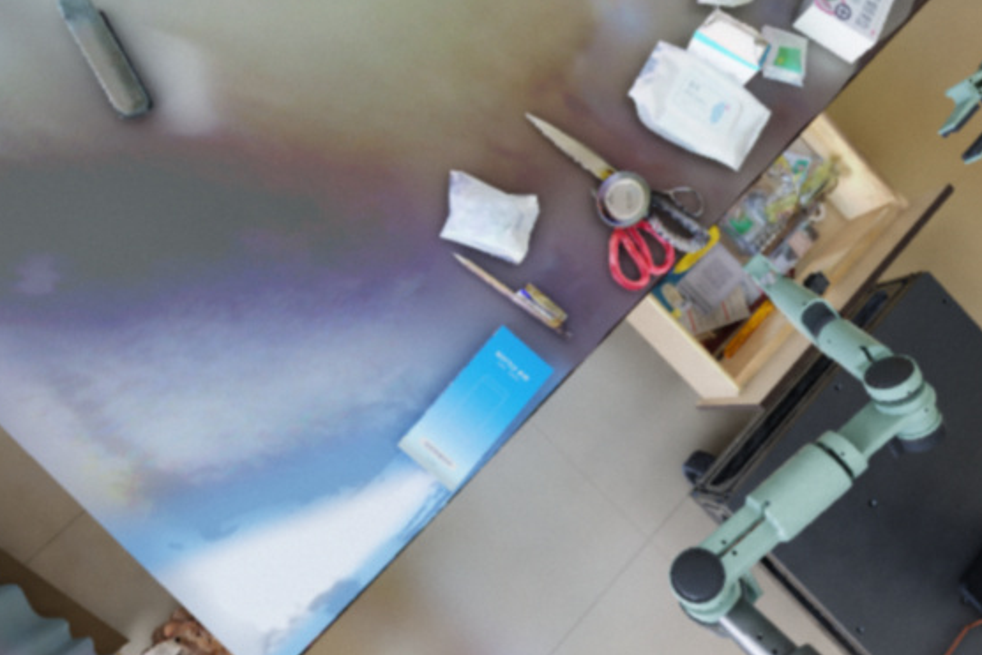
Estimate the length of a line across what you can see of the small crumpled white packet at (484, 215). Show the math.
True span ≈ 9.9 cm
Edge pixels: (450, 204), (529, 231)
Span in pixels = √((529 − 450)² + (231 − 204)²) = 83 px
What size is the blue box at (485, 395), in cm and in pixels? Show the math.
True span ≈ 17.4 cm
Edge pixels: (425, 467), (527, 347)
Span in pixels = √((527 − 425)² + (467 − 347)²) = 157 px
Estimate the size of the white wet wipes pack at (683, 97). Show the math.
True span ≈ 17.1 cm
Edge pixels: (641, 73), (755, 139)
Span in pixels = √((755 − 641)² + (139 − 73)²) = 132 px
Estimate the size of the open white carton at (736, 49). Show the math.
True span ≈ 9.1 cm
Edge pixels: (701, 26), (761, 65)
Span in pixels = √((761 − 701)² + (65 − 26)²) = 72 px
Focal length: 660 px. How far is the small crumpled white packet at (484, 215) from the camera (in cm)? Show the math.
Distance = focal length × true span / span in pixels = 660 × 9.9 / 83 = 78.7 cm
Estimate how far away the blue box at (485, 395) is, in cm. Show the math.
Distance = focal length × true span / span in pixels = 660 × 17.4 / 157 = 73.1 cm
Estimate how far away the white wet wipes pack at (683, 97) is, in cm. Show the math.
Distance = focal length × true span / span in pixels = 660 × 17.1 / 132 = 85.5 cm
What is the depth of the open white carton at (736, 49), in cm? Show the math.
Distance = focal length × true span / span in pixels = 660 × 9.1 / 72 = 83.4 cm
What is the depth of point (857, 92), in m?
1.52
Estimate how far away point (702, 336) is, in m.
1.16
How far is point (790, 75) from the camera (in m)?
0.89
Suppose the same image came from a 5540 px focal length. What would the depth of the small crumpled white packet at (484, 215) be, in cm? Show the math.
Distance = focal length × true span / span in pixels = 5540 × 9.9 / 83 = 660.8 cm
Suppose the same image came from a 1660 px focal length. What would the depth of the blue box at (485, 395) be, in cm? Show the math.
Distance = focal length × true span / span in pixels = 1660 × 17.4 / 157 = 184.0 cm
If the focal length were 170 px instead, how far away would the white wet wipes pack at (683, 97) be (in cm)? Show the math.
Distance = focal length × true span / span in pixels = 170 × 17.1 / 132 = 22.0 cm
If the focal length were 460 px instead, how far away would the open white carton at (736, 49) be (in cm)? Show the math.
Distance = focal length × true span / span in pixels = 460 × 9.1 / 72 = 58.1 cm
